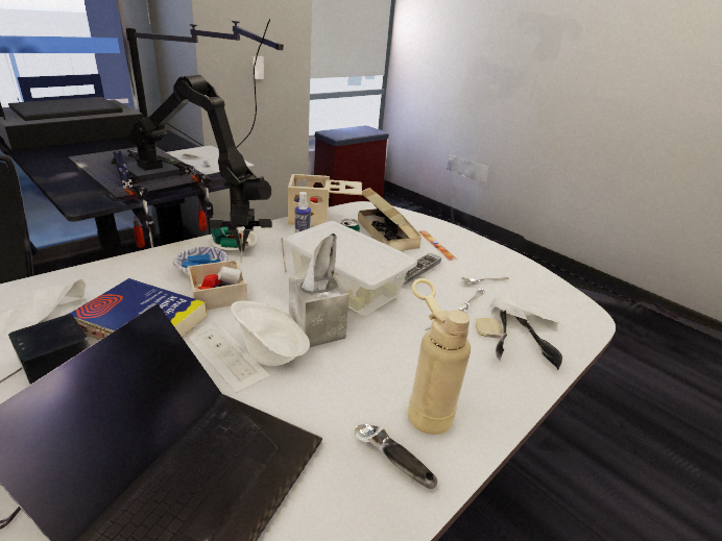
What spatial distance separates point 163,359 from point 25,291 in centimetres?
61.4

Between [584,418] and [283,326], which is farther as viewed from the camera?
[584,418]

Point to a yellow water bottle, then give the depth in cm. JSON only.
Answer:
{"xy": [443, 365], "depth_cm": 79.9}

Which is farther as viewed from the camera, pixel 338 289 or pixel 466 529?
pixel 466 529

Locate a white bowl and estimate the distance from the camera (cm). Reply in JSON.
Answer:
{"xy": [261, 325], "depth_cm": 108.9}

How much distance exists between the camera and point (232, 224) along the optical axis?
4.389 ft

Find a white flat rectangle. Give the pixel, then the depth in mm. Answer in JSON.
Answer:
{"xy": [239, 364], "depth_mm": 1013}

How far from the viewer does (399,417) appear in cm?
91.9

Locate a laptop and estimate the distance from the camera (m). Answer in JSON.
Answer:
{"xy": [189, 458], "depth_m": 0.787}

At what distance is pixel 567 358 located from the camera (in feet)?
3.68

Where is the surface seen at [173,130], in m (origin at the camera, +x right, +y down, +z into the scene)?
(-1.108, -0.827, 2.724)

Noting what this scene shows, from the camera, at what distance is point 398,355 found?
3.541 feet

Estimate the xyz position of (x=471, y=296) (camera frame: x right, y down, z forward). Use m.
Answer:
(0.318, 0.075, 1.329)

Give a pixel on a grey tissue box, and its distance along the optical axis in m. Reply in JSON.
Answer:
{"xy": [320, 318], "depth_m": 1.051}

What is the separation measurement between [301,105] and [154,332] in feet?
7.30

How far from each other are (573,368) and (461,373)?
1.380ft

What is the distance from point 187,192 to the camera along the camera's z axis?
1461 millimetres

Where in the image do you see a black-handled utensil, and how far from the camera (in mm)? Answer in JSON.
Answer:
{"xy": [408, 467], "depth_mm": 795}

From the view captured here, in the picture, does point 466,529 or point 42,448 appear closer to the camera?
point 42,448

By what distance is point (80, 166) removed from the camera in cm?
155.6

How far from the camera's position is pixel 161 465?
771mm

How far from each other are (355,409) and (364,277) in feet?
1.09

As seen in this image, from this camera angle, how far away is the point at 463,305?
1.27 metres
